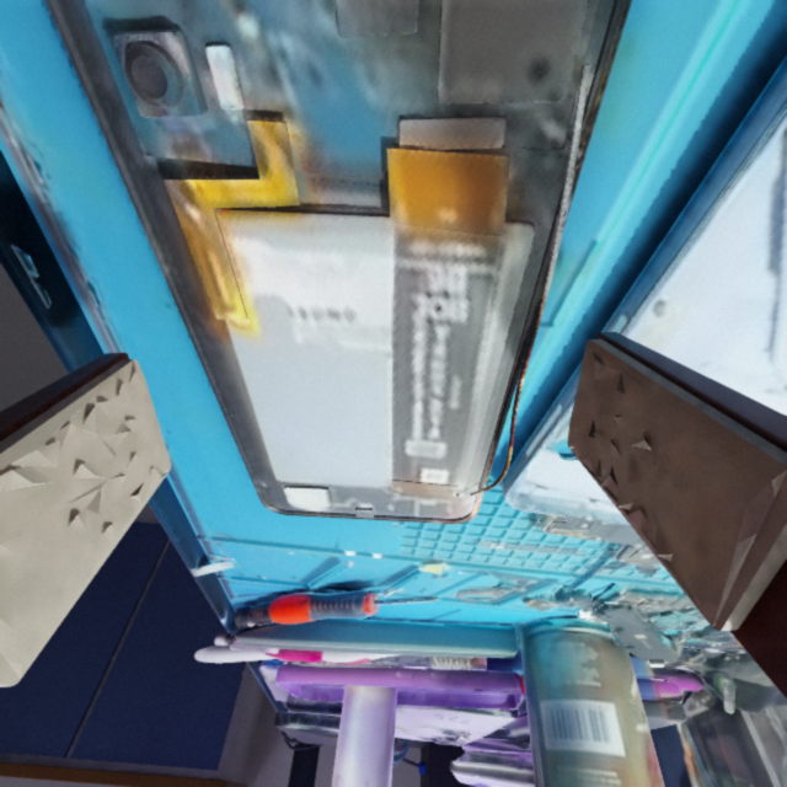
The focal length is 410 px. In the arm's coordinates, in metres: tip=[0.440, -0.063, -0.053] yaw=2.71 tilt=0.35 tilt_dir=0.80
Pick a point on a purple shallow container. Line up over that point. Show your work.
Purple shallow container: pixel (423, 679)
Where the gripper would land: (378, 348)
Offset right in the image ≈ 0.022 m
Offset up in the image ≈ -0.262 m
Image right, in the arm's axes = (cos(yaw), sin(yaw)) = (cos(2.71), sin(2.71)) = (-0.908, 0.418)
Image up, in the arm's axes = (-sin(yaw), cos(yaw)) = (-0.418, -0.908)
Move = offset right × image right + offset up × image up = 0.022 × (-0.908, 0.418) + (-0.262) × (-0.418, -0.908) = (0.090, 0.247) m
New position = tip + move = (0.440, -0.063) + (0.090, 0.247) = (0.530, 0.184) m
Distance to move = √(0.090² + 0.247²) = 0.263 m
Already lined up (within 0.02 m)? 0.263 ≥ 0.02, so no
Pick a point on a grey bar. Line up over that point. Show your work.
Grey bar: pixel (446, 644)
Where the gripper would land: (378, 348)
Offset right in the image ≈ 0.032 m
Offset up in the image ≈ -0.208 m
Image right, in the arm's axes = (cos(yaw), sin(yaw)) = (cos(2.71), sin(2.71)) = (-0.908, 0.418)
Image up, in the arm's axes = (-sin(yaw), cos(yaw)) = (-0.418, -0.908)
Move = offset right × image right + offset up × image up = 0.032 × (-0.908, 0.418) + (-0.208) × (-0.418, -0.908) = (0.058, 0.202) m
New position = tip + move = (0.440, -0.063) + (0.058, 0.202) = (0.498, 0.139) m
Distance to move = √(0.058² + 0.202²) = 0.210 m
Already lined up (within 0.02 m)? 0.210 ≥ 0.02, so no
